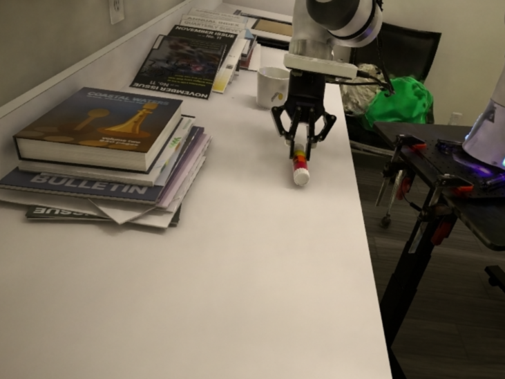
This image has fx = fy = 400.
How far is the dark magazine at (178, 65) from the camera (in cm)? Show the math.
Real size ≈ 19.8 cm
Edges: (145, 60), (217, 72)
Size in the image = √((217 - 145)² + (72 - 60)²) = 73 px
Depth = focal length × real size / size in the image = 400 × 19.8 / 73 = 108.5 cm
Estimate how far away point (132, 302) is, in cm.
48.5
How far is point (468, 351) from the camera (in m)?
1.599
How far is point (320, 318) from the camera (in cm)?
51.8
